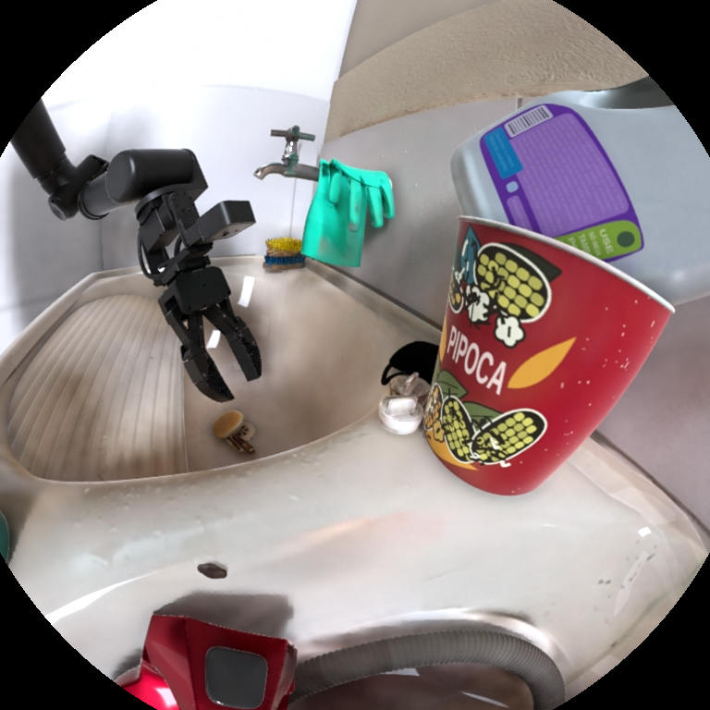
[request] Is the distance from the camera to the green rubber glove at pixel (374,182) greater than the distance to the red printed bucket at pixel (542,306)?
[reply] yes
[request] How far from the green rubber glove at pixel (374,182) is the clear cap at pixel (402,414) (cm)? Roughly is fine. Reply in plain English.
[reply] They're about 35 centimeters apart.
[request] What depth would a depth sensor at the camera report for the spot at (655,302) (cm)? Roughly is fine. Reply in plain English.
[reply] The camera is 7 centimeters from the spot at (655,302).
